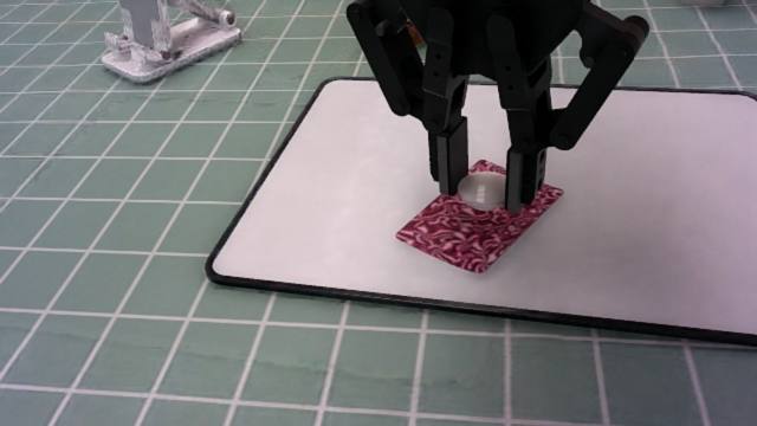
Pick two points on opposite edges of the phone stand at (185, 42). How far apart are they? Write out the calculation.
True size: about 10.5 cm
Edges: (105, 42), (237, 42)
Apparent size = 237 - 105 = 132 px
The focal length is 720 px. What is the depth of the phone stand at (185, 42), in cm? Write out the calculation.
Depth = focal length * true size / apparent size = 720 * 10.5 / 132 = 57.3 cm
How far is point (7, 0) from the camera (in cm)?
74.4
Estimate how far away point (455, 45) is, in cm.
31.3
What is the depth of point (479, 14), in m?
0.30
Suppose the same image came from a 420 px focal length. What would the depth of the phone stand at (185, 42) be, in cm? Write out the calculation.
Depth = focal length * true size / apparent size = 420 * 10.5 / 132 = 33.4 cm
